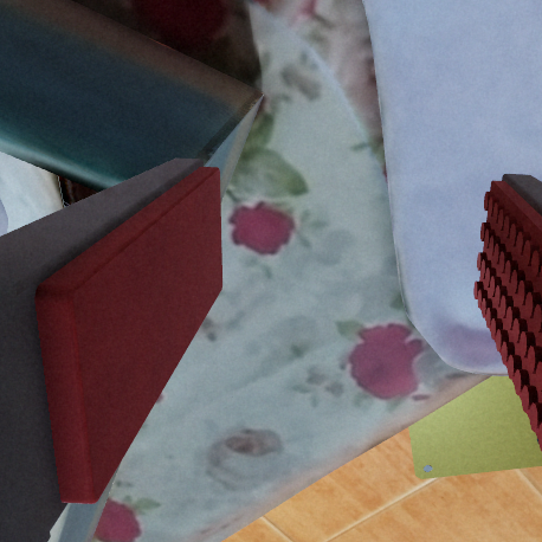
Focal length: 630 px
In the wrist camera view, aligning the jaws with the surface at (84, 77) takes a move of 7.1 cm to the left and 2.2 cm up.
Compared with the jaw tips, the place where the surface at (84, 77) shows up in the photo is higher.
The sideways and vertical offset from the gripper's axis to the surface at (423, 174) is 2.5 cm to the right and 1.7 cm down.
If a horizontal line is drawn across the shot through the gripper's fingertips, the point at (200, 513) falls below it.
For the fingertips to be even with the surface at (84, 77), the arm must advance 6.9 cm.
